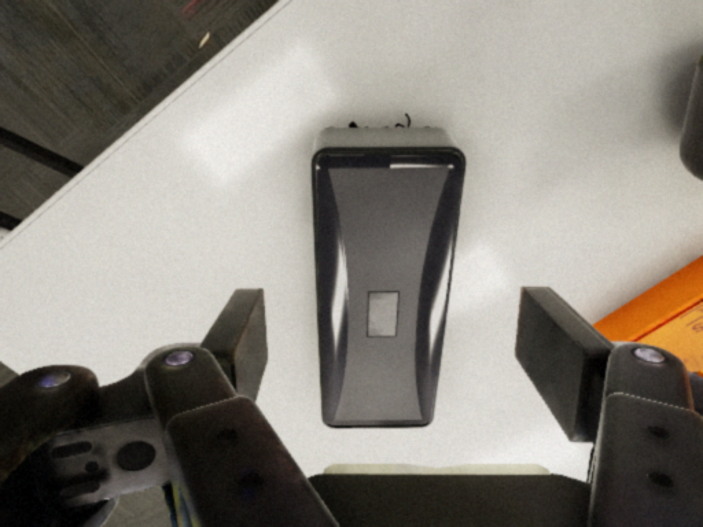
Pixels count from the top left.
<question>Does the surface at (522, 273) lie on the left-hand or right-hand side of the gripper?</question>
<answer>Easy: right.</answer>
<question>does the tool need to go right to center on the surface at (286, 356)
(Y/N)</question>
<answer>N</answer>
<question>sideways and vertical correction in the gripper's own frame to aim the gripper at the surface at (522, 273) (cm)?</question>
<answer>It's 6.0cm right and 1.0cm down in the gripper's frame.</answer>
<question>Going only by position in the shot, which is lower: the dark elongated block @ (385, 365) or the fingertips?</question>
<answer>The dark elongated block @ (385, 365) is lower in the shot.</answer>
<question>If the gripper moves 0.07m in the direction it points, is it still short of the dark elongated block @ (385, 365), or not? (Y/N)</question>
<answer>N</answer>
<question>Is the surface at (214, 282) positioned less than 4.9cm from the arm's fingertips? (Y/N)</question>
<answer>N</answer>
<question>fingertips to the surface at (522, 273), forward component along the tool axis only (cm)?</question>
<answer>6.1cm or so.</answer>
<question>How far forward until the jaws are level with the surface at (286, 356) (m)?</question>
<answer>Looks like 0.069m.</answer>
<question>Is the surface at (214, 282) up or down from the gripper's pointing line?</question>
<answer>In the gripper's frame, pointing straight at the surface at (214, 282) requires the gripper to move down.</answer>
